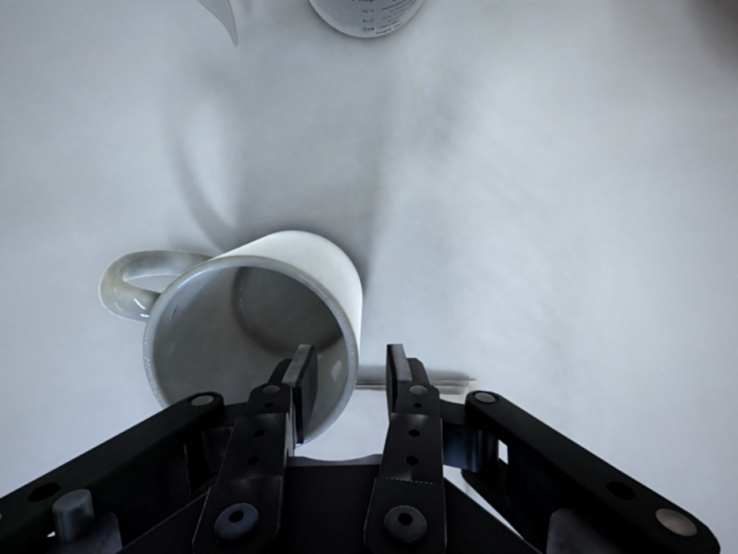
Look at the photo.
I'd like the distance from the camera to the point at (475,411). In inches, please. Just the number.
4.1
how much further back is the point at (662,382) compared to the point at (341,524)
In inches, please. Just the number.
7.3
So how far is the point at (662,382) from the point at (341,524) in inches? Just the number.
10.8
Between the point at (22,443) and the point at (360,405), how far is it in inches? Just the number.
9.3
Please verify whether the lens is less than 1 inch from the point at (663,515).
no
